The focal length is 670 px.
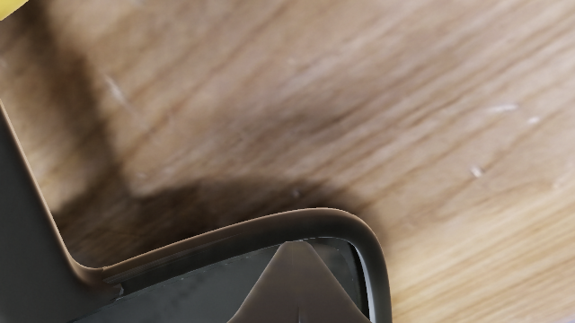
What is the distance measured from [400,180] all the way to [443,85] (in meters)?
0.034

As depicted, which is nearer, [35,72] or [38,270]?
[38,270]

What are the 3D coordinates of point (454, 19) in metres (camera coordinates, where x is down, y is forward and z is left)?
(-0.034, 0.162, -0.040)

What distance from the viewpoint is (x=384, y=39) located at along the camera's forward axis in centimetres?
16.5

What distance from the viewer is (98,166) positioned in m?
0.191

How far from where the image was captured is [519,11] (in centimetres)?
16.0

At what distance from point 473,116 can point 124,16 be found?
94mm

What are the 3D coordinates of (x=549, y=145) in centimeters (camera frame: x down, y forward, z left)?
(-0.4, 18.8, -7.3)

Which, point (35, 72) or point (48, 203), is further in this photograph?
point (48, 203)

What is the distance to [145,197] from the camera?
19.9 centimetres

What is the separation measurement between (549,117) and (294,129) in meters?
0.069

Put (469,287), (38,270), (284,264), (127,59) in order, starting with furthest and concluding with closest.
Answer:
1. (469,287)
2. (127,59)
3. (38,270)
4. (284,264)

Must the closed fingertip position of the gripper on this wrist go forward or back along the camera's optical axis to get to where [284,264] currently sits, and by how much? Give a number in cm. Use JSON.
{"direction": "back", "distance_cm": 1.7}

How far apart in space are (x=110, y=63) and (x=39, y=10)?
0.020m

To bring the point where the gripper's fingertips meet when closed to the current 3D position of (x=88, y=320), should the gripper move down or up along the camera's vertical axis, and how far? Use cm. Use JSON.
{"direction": "down", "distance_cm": 2.2}

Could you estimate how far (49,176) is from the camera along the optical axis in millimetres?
193

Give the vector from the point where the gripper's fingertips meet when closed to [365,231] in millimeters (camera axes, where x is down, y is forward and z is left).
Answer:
(1, 80, -21)

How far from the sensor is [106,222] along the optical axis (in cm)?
20.6

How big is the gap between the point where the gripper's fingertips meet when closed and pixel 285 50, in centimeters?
7.1

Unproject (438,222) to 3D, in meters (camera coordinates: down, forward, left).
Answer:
(0.019, 0.208, -0.047)

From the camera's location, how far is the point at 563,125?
7.21 inches

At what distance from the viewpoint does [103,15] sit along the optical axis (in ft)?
0.524

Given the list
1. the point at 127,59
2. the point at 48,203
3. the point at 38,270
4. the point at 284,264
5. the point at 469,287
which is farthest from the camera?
the point at 469,287

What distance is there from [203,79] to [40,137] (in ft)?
0.163

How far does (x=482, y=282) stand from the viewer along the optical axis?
227 millimetres

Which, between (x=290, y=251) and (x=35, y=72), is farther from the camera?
(x=35, y=72)

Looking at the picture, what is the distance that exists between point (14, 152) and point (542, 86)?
0.128 metres
